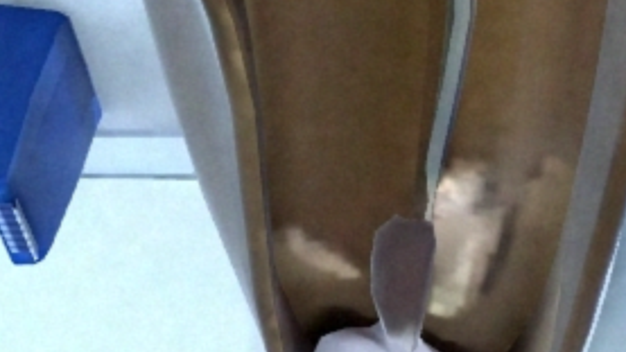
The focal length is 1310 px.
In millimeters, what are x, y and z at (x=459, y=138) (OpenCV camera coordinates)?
(21, -5, 188)

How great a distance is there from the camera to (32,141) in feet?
1.790

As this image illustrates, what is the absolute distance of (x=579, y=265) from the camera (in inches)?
7.01

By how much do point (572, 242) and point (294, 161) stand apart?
4.5 centimetres

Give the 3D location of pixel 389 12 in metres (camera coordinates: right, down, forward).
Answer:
(0.010, -0.021, 0.168)

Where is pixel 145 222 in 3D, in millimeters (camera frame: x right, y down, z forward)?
(-84, 24, 678)

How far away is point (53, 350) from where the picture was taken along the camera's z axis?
79.5 centimetres

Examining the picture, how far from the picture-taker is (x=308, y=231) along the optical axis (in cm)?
21.8

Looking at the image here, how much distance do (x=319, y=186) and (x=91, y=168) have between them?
457 mm

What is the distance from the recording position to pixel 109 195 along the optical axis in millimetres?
661

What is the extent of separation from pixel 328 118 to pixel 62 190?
1.312 feet

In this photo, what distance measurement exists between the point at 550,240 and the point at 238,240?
0.173 feet

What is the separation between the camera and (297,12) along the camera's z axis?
176 millimetres

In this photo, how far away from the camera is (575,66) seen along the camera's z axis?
17.7cm

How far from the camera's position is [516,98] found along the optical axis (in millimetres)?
181

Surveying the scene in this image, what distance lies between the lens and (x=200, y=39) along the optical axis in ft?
0.563
